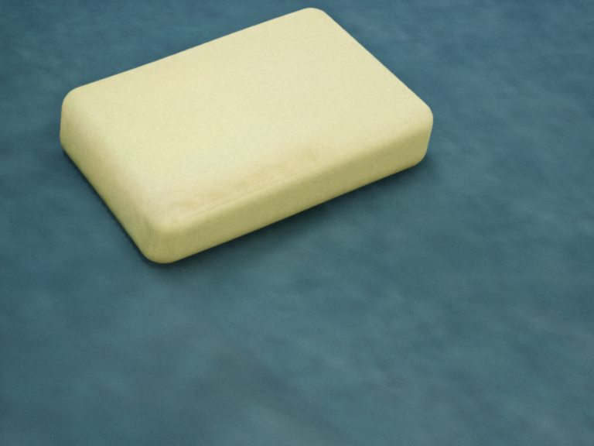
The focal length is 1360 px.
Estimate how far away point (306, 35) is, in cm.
44.7
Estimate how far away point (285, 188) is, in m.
0.398
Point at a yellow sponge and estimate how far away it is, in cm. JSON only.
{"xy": [211, 138], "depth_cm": 41.1}
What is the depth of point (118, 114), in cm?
41.6
